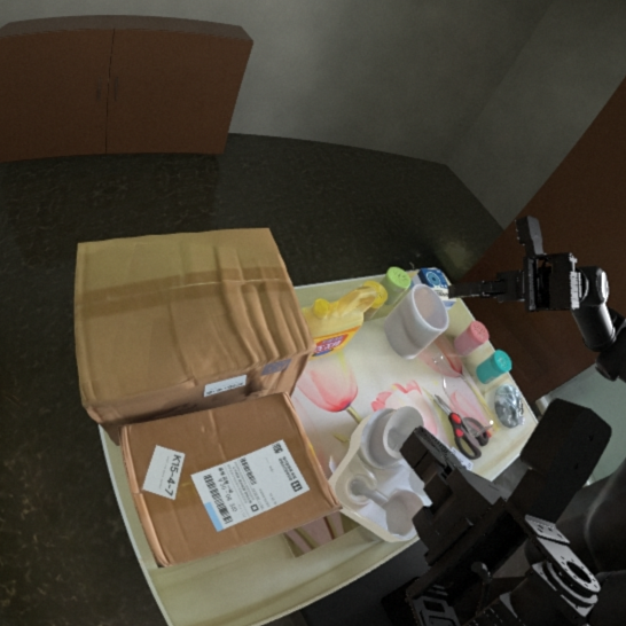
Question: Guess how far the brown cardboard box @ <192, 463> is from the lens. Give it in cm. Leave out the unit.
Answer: 37.8

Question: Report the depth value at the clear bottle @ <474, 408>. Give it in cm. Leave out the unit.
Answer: 68.4

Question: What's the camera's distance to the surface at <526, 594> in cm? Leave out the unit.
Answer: 11.1

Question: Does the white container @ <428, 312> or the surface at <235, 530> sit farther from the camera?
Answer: white container @ <428, 312>

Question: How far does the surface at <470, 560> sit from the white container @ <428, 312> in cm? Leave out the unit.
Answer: 65.5

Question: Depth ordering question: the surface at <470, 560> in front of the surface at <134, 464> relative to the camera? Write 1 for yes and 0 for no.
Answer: 1

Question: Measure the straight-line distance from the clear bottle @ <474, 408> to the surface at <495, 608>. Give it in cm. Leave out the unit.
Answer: 62.7

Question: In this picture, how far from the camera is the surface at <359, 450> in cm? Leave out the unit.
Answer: 57.5

